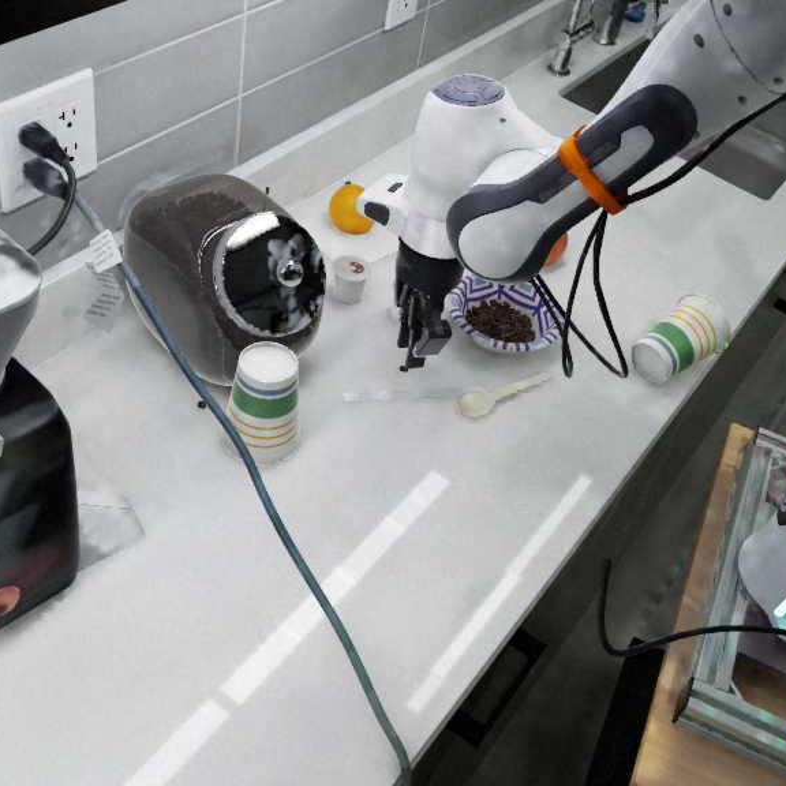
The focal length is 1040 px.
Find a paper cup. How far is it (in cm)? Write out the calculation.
Pixel: (680, 329)
Edges: (646, 379), (719, 307)
Apparent size = sqrt((719 - 646)**2 + (379 - 307)**2) = 103 px
Physical size ~ 13.2 cm
Distance from the camera = focal length * physical size / apparent size = 1040 * 13.2 / 103 = 133.3 cm
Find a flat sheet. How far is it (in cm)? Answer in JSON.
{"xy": [103, 531], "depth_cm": 101.3}
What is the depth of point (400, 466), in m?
1.153
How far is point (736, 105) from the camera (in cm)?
85.5
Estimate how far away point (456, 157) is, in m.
1.002
